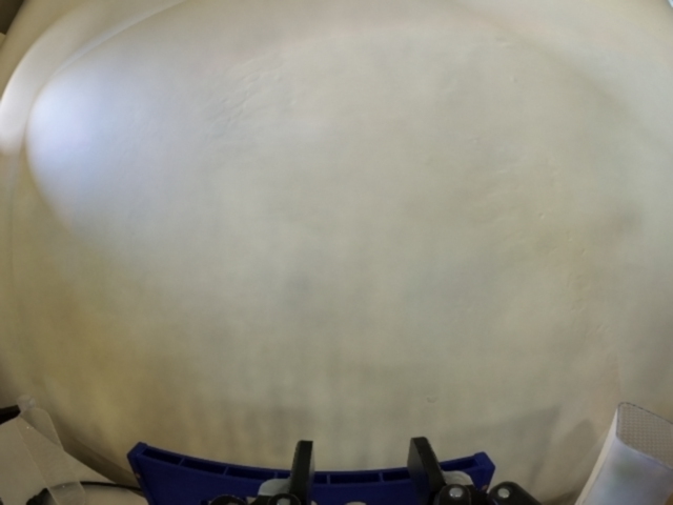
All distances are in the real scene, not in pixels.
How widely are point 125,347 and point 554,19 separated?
78.6cm

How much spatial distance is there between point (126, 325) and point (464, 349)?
17.24 inches

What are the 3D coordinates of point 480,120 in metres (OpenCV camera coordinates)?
(0.154, -0.141, 0.268)

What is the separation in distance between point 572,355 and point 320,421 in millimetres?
315

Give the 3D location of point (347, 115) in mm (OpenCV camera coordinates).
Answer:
(12, -144, 287)

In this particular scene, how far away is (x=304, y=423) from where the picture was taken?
0.30 meters

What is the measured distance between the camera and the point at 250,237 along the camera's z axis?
0.30 m

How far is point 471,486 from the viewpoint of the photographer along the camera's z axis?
0.08 m

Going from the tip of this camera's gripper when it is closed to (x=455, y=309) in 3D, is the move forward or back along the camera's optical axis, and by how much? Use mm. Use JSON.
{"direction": "forward", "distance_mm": 155}

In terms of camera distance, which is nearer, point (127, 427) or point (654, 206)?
point (654, 206)

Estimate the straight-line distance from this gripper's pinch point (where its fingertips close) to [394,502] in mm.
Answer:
74

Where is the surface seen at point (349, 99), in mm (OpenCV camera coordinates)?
(14, -164, 286)

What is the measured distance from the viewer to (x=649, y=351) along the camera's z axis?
23.6 centimetres

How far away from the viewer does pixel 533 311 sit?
267 millimetres

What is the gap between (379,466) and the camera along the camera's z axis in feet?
0.97

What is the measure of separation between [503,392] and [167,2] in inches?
30.20

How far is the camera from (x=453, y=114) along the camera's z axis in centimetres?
27.2

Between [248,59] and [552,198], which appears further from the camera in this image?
[248,59]

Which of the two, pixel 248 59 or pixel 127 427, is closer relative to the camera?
pixel 248 59

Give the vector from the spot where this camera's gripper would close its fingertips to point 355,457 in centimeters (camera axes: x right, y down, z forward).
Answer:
(1.1, 14.9, 17.4)

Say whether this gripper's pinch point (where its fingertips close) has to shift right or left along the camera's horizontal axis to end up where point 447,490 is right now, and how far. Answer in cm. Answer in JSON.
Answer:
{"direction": "right", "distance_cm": 2.9}

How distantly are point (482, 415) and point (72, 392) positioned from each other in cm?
71.8

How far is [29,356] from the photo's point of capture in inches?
15.82

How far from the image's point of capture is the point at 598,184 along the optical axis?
248 millimetres

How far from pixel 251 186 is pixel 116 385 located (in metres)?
0.39
